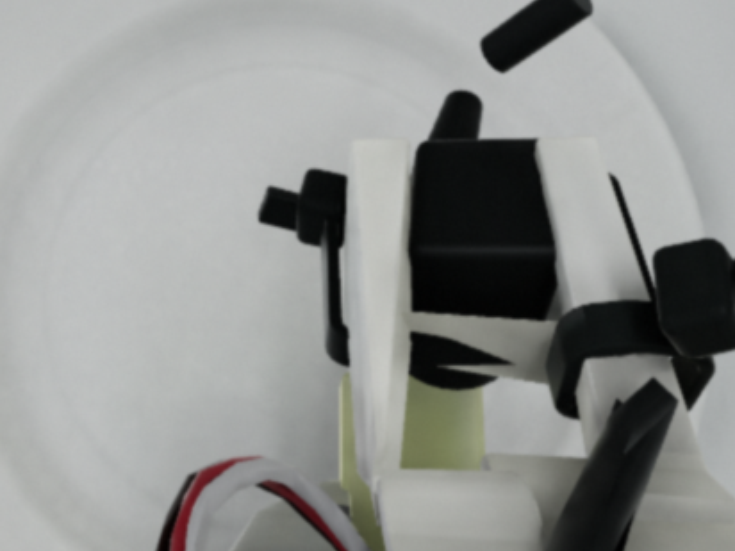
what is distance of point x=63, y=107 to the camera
about 18.3cm
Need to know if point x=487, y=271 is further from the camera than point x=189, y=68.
no
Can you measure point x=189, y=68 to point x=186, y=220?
about 3.5cm
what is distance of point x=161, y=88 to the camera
about 18.7cm
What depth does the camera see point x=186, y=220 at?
about 18.1cm
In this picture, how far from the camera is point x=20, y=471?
about 16.7cm
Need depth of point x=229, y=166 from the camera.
about 18.4cm
